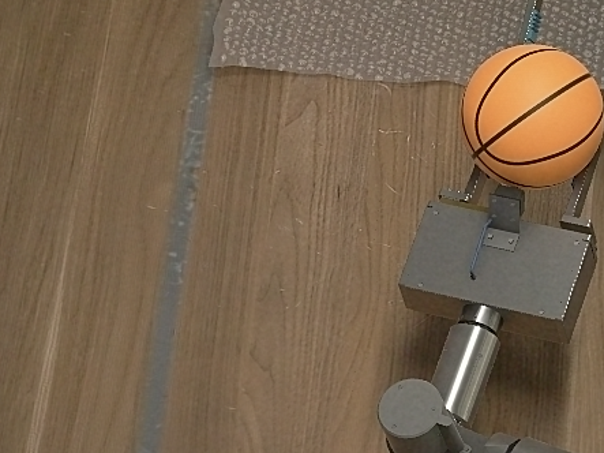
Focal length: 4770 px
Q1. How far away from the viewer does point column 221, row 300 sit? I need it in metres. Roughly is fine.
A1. 4.2

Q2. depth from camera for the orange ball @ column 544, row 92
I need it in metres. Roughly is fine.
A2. 3.9

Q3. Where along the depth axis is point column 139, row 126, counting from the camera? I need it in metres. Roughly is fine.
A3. 4.3

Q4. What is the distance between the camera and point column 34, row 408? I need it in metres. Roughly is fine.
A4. 4.1

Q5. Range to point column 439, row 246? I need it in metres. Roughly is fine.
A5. 4.0

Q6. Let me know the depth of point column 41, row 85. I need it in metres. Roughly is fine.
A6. 4.4

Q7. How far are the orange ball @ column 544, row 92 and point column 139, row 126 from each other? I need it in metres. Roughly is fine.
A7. 0.6

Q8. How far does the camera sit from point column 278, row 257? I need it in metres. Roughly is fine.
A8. 4.2

